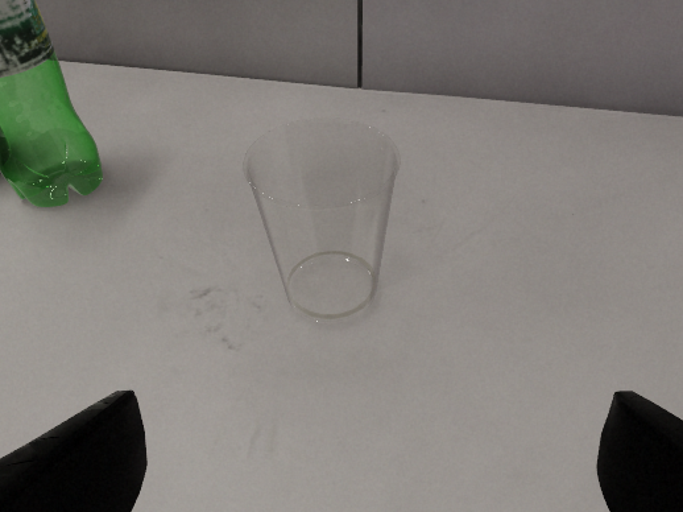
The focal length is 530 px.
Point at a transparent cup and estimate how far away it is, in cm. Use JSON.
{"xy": [323, 222], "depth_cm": 23.8}
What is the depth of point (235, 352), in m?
0.288
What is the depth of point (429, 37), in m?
0.463
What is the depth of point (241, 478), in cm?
24.0
